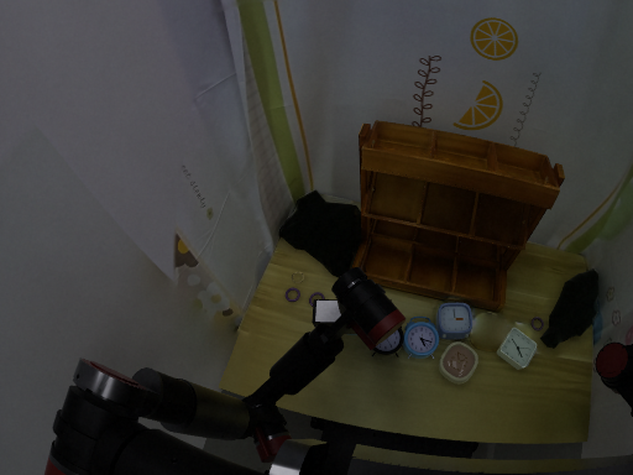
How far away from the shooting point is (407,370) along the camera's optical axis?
0.728 meters

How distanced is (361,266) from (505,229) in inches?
15.31

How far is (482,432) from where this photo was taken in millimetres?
607

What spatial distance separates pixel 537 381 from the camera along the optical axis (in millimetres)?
646

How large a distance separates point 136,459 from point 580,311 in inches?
38.01

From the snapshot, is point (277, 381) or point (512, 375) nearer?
point (277, 381)

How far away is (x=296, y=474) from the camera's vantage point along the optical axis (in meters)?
0.139

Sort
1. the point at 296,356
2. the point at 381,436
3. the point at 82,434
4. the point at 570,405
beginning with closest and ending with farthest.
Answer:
1. the point at 82,434
2. the point at 296,356
3. the point at 570,405
4. the point at 381,436

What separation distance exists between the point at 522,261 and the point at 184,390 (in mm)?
933

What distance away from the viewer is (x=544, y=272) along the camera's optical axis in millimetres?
812

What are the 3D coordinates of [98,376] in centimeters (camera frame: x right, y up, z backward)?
(-18.6, -11.8, -21.8)

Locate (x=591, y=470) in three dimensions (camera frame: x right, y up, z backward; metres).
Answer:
(0.143, -0.121, -0.095)

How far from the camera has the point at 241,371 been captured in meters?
0.775

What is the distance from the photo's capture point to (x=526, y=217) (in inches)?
25.86

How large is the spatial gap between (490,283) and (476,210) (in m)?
0.263

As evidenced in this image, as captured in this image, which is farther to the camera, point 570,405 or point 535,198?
point 570,405

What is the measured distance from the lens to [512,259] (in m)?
0.750
